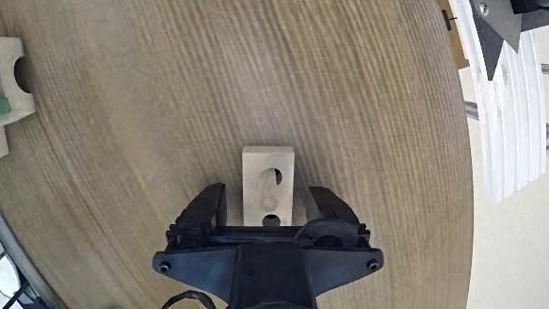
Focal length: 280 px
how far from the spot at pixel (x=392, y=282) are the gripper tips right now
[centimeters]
roughly 13.6 cm

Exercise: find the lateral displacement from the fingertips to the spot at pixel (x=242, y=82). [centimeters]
1.5 cm left

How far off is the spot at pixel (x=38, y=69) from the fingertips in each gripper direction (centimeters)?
16.7 cm left; 9.4 cm up; 0.8 cm forward

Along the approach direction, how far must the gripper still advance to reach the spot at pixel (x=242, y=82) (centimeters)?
roughly 0.6 cm

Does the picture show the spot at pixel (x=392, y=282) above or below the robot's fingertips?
below

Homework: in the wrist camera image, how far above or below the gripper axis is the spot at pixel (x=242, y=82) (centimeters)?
7.2 cm up

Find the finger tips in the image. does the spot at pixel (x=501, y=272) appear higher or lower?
lower

